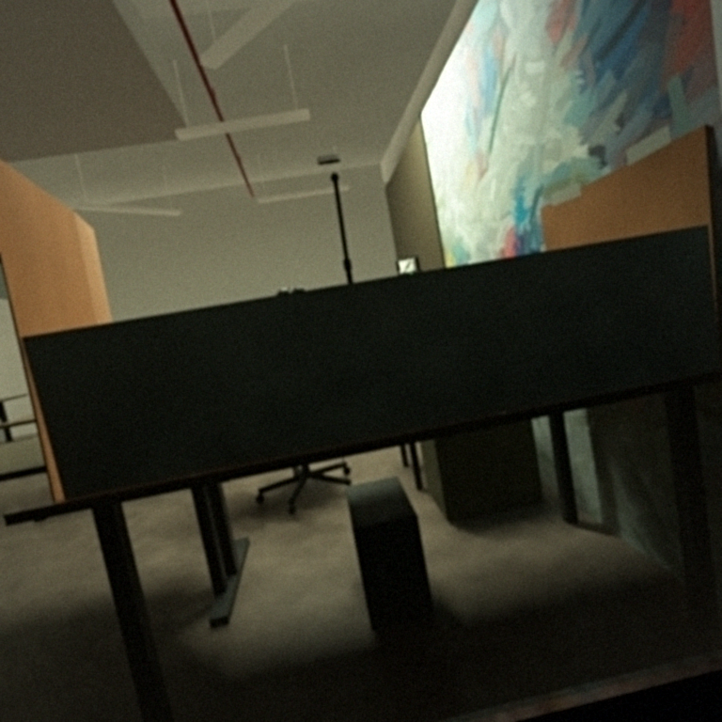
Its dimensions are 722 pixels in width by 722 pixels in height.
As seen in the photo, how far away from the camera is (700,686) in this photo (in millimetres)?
1107

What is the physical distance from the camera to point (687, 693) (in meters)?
1.10

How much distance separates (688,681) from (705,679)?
0.141ft

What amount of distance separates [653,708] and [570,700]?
0.655 feet

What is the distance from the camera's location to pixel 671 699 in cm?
110.3

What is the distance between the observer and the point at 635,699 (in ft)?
3.59

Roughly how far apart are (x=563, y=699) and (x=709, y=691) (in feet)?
1.15

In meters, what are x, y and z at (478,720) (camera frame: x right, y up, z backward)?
(0.273, -0.839, -1.089)

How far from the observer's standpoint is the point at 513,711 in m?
1.10

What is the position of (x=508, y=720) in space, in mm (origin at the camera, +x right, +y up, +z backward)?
(339, -828, -1075)

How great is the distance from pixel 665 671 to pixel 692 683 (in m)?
0.06

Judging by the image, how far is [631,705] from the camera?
1.09 meters

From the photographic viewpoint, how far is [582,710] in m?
1.08

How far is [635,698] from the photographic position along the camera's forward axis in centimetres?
109.4

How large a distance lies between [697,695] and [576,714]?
300 millimetres

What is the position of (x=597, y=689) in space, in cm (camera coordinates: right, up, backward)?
(56.4, -78.4, -111.4)

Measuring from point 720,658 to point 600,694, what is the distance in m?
0.32

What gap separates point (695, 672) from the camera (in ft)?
3.65
